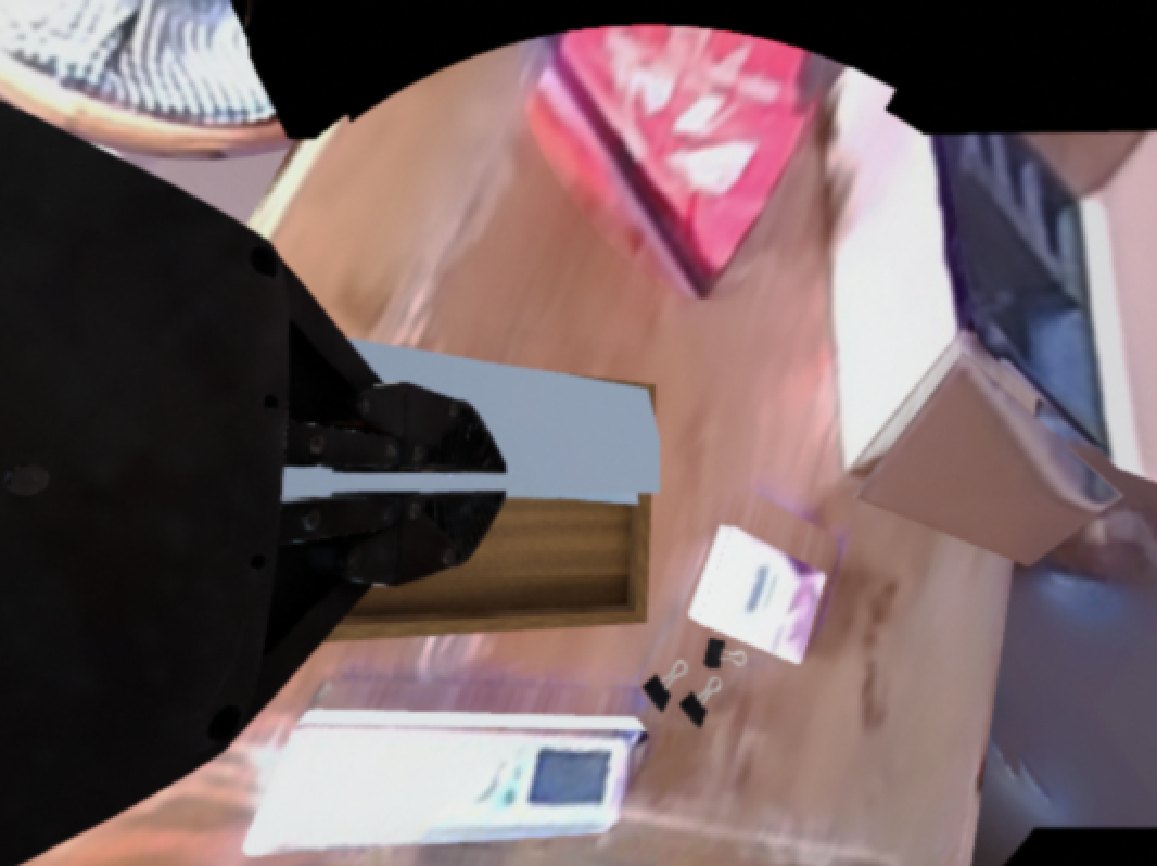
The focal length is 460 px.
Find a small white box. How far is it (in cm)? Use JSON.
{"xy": [767, 595], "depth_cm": 34.3}
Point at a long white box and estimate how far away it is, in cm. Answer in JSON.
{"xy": [504, 786], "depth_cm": 26.9}
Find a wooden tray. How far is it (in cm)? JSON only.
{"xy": [489, 619], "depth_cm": 26.9}
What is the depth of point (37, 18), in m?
0.482
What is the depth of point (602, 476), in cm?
21.3
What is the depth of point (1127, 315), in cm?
31.7
